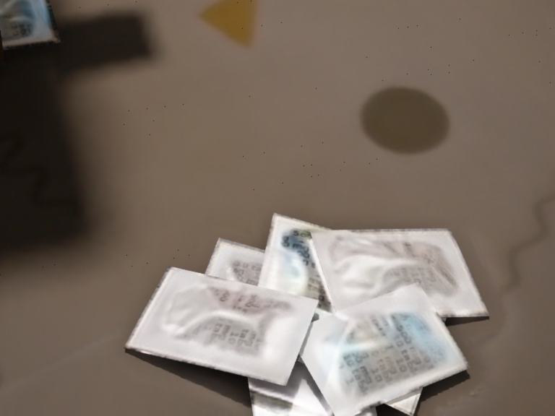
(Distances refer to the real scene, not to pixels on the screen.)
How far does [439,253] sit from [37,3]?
0.583 feet

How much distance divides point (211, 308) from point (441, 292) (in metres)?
0.074

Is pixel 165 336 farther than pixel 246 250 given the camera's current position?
No

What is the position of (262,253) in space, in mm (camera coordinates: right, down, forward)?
(-5, 15, 400)

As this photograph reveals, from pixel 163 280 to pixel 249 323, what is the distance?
0.120 feet

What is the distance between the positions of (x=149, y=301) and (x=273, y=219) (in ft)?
0.163

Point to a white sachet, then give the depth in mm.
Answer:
(274, 331), 368 mm

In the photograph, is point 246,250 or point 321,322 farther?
point 246,250

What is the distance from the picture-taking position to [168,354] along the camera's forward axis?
370mm

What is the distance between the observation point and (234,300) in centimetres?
38.0

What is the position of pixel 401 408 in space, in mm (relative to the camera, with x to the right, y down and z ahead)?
(37, 60, 366)

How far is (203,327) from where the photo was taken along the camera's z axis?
373 mm

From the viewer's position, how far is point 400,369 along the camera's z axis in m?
0.370

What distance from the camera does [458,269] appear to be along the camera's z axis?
1.318ft

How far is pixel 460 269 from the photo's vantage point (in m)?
0.402

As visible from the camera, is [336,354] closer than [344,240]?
Yes

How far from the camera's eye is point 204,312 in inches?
14.86

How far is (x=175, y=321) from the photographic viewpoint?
0.377 m
